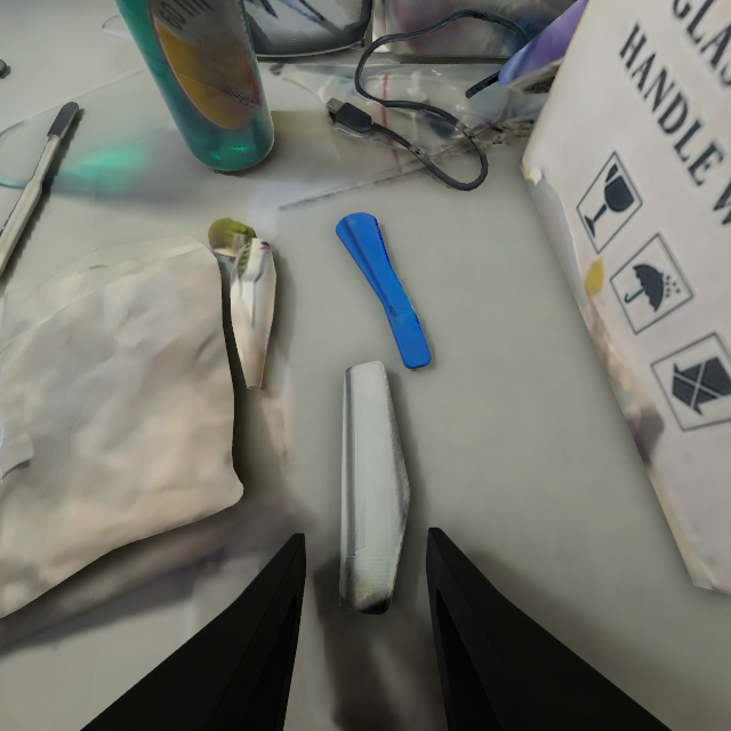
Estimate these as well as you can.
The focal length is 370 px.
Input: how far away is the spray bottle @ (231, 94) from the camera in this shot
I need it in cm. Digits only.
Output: 13.7
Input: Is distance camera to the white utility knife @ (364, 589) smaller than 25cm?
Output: yep
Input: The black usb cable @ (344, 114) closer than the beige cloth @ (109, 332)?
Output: nope
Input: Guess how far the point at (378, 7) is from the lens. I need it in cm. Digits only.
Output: 17.9
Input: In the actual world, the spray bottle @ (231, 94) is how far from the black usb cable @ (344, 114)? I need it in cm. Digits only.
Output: 5.5
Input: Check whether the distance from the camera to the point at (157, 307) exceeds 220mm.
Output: nope
